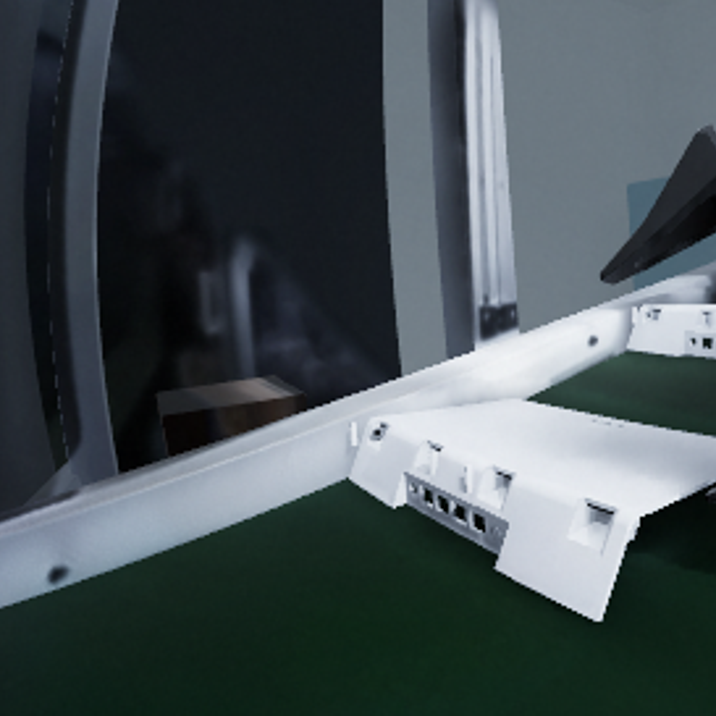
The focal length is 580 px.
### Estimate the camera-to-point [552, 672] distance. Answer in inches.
7.2 inches.

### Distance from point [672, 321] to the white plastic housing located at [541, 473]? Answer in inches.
11.4 inches.

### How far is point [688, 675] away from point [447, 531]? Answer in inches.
6.3 inches.

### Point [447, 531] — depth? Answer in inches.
12.0 inches.

